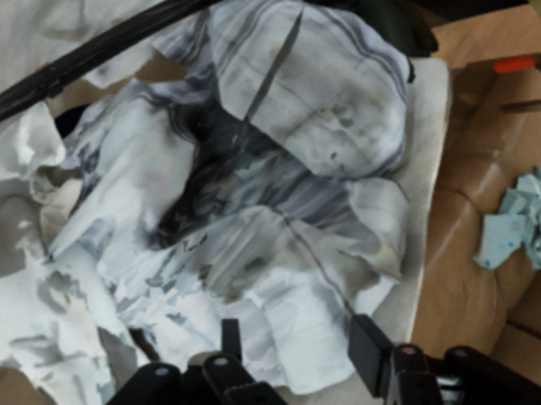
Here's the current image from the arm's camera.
measured fingertip distance to the surface at x=321, y=41: 148 millimeters
